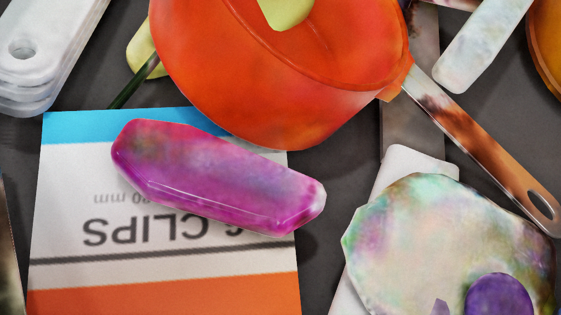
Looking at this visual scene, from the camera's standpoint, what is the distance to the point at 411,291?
0.762 ft

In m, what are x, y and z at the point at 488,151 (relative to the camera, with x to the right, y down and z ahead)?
(0.062, -0.002, 0.261)

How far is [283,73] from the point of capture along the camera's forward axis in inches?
8.97

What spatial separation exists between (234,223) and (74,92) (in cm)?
7.9

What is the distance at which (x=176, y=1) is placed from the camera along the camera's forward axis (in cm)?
23.9

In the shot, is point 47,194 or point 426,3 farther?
point 426,3

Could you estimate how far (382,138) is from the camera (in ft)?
0.905

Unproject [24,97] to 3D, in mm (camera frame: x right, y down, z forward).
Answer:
(-71, -17, 245)

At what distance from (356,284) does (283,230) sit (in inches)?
0.94

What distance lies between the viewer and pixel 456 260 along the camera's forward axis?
240 millimetres

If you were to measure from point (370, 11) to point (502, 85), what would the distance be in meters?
0.058

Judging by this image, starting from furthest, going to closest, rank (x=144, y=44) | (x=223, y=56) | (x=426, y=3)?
(x=426, y=3), (x=144, y=44), (x=223, y=56)

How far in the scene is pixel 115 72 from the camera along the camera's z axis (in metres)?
0.284

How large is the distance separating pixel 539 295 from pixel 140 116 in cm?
12.7

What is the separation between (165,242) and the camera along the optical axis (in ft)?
0.793

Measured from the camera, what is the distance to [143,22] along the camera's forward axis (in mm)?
295

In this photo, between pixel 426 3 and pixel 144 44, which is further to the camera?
pixel 426 3
